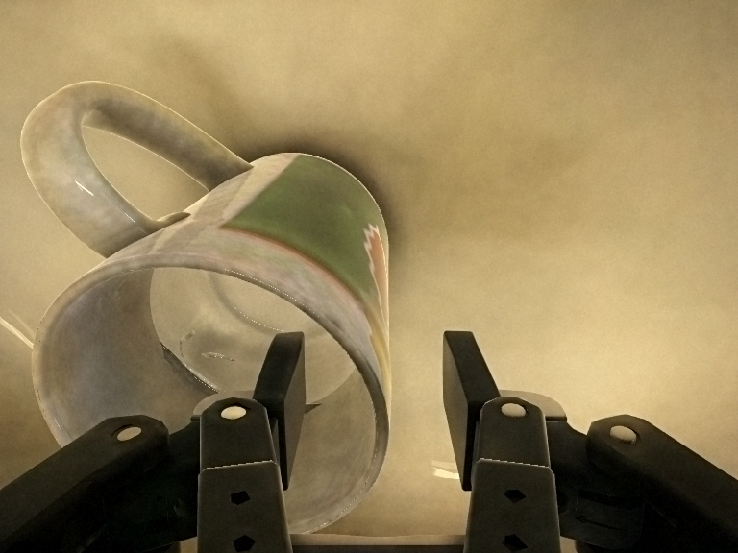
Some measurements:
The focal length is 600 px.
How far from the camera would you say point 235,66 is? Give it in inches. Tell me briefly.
Estimated at 8.5 inches.
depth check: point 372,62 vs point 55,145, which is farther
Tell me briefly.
Looks like point 372,62.
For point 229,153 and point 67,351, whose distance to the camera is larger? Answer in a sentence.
It's point 229,153.
